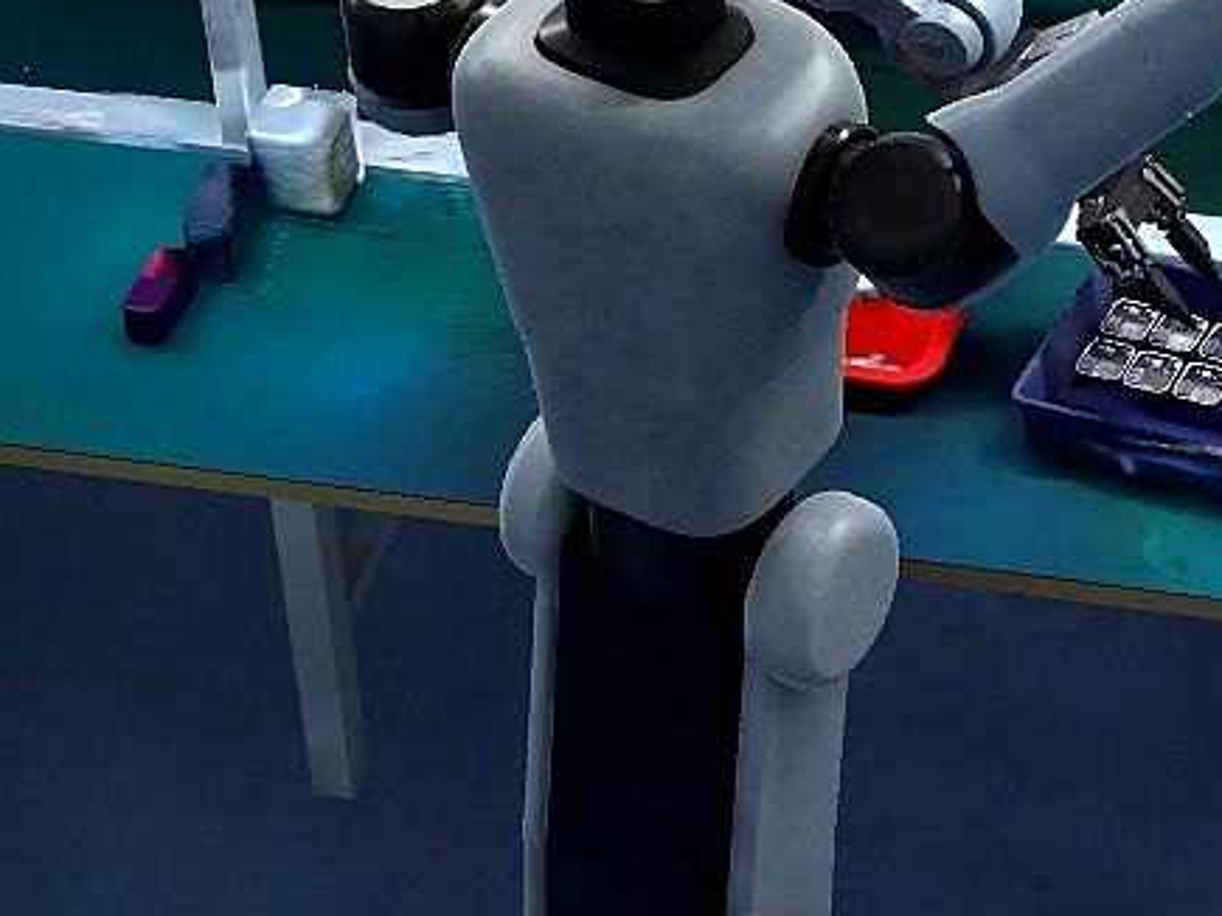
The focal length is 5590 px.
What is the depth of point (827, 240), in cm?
371.9
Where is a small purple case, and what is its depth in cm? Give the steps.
Pixel: (172, 273)
Edge pixels: (131, 342), (189, 250)
Span in pixels = √((189 - 131)² + (342 - 250)²) = 109 px
Real span ≈ 9.0 cm
Distance from the camera = focal length · real span / span in pixels = 5590 · 9.0 / 109 = 461.6 cm
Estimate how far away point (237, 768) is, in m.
5.089
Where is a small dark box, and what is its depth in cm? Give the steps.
Pixel: (214, 223)
Edge pixels: (221, 162), (221, 283)
Span in pixels = 283 - 162 = 121 px
Real span ≈ 9.9 cm
Distance from the camera = focal length · real span / span in pixels = 5590 · 9.9 / 121 = 457.4 cm
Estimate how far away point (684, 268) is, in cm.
371.7
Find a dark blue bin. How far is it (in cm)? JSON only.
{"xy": [1189, 445], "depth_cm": 417.8}
